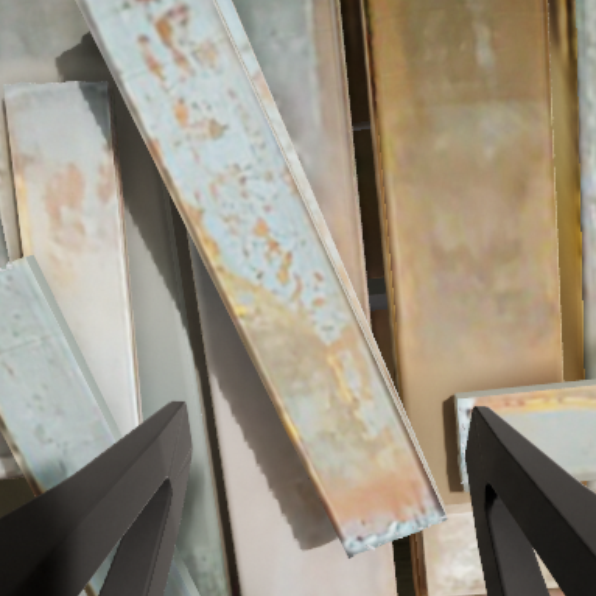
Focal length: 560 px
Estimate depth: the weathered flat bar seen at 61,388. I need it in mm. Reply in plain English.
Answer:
Close to 236 millimetres.
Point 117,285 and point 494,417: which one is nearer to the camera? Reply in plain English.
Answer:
Should be point 494,417.
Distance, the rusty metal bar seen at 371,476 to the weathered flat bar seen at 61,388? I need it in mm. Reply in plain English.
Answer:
Roughly 129 millimetres in a straight line.
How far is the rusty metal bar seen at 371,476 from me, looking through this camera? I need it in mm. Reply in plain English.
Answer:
I'd estimate 218 millimetres.
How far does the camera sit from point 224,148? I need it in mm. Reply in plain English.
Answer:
Maybe 196 millimetres.
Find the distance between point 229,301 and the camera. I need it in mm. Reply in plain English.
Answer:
Looks like 207 millimetres.
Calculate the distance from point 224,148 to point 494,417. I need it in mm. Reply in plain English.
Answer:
Straight line: 134 millimetres.
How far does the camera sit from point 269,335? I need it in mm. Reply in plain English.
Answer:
209 millimetres, roughly.
